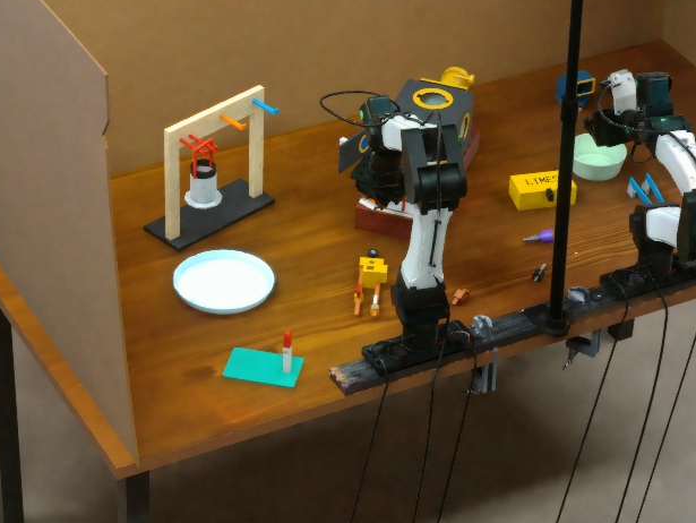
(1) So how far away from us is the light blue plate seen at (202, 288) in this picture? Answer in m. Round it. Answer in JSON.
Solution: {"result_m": 4.1}
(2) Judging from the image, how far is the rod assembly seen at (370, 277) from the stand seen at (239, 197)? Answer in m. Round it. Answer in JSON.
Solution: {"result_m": 0.4}
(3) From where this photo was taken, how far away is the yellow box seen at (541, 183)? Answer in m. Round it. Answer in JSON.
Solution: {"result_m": 4.4}
